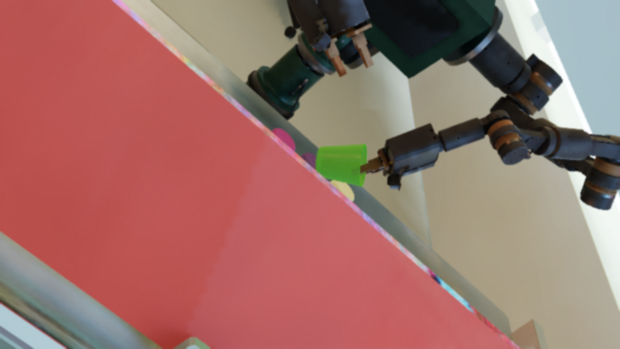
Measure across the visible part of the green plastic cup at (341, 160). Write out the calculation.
Real size ≈ 6.6 cm
Endpoints: (341, 145), (341, 181)
Apparent size = 181 - 145 = 36 px
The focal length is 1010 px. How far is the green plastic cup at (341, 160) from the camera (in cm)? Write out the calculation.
Distance from the camera = focal length * real size / apparent size = 1010 * 6.6 / 36 = 185.2 cm
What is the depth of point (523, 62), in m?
2.30
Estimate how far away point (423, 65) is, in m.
2.27
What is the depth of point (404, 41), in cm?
222.8
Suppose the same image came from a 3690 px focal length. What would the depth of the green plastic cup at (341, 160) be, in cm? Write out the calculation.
Distance from the camera = focal length * real size / apparent size = 3690 * 6.6 / 36 = 676.5 cm
